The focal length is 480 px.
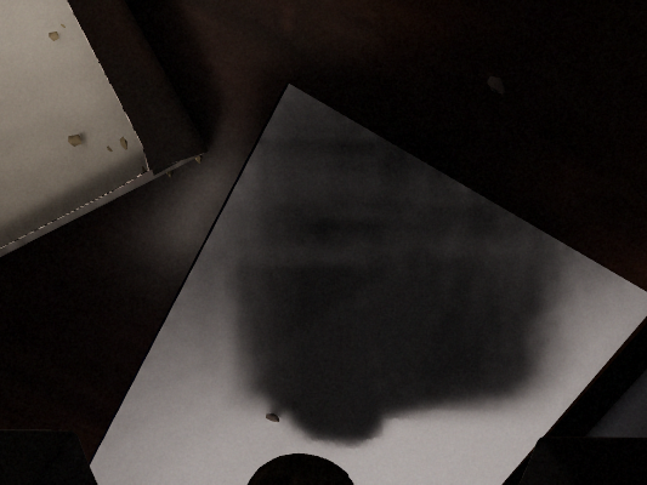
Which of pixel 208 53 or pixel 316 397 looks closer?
pixel 208 53

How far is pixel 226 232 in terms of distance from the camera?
0.161m

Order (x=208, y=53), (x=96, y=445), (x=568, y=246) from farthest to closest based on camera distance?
(x=96, y=445), (x=568, y=246), (x=208, y=53)

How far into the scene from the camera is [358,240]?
0.164 meters

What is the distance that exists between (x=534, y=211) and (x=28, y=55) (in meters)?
0.169

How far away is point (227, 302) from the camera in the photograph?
16.9cm

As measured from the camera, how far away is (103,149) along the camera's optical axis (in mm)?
153

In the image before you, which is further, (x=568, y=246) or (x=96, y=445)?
(x=96, y=445)

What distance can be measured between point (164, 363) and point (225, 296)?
0.118 ft

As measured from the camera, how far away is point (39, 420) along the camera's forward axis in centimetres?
18.5

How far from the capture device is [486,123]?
15.6cm

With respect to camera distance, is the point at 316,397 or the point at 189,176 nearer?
the point at 189,176

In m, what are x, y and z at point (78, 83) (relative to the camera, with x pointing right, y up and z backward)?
(-0.076, 0.049, -0.146)

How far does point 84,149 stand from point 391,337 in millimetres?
122

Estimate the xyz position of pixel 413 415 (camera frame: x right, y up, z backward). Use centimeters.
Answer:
(3.4, -6.6, -18.6)

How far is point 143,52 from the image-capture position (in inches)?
5.31

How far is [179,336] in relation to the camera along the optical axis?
6.77 inches

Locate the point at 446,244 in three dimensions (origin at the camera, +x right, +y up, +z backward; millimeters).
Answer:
(41, -1, -165)

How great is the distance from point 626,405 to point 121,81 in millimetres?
189

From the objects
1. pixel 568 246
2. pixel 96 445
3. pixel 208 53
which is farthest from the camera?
pixel 96 445

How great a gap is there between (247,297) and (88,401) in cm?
7.8

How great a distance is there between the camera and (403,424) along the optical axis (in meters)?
0.187

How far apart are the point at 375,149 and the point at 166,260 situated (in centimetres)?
8.1
